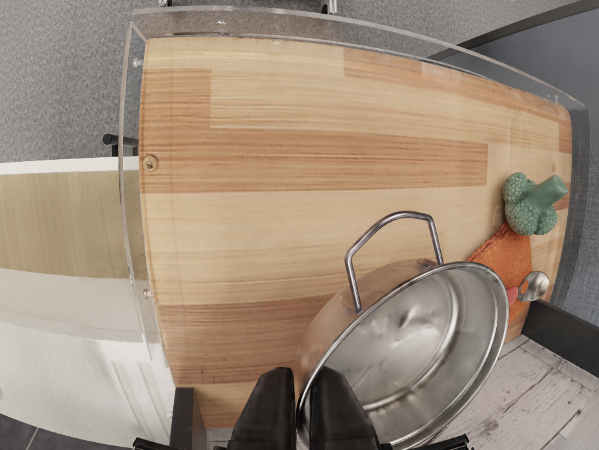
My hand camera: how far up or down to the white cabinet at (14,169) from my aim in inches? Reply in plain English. In end-effector coordinates, the vertical delta from the gripper's pointing axis to the white cabinet at (14,169) is 3.1 in up.
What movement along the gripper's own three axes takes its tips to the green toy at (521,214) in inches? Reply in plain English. To bring the fingertips to the green toy at (521,214), the gripper must move 6.2 in right, 1.8 in up and 3.0 in forward.
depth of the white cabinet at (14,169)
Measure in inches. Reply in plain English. The z-distance from the camera to the white cabinet at (14,169) is 7.7 in.
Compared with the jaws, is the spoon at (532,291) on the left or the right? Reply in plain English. To bring the tool in line with the spoon at (532,291), nudge it right.
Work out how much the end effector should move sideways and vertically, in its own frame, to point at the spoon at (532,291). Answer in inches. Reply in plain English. The sideways and vertical offset from the gripper's axis to the spoon at (532,291) is 8.8 in right and 1.5 in down.
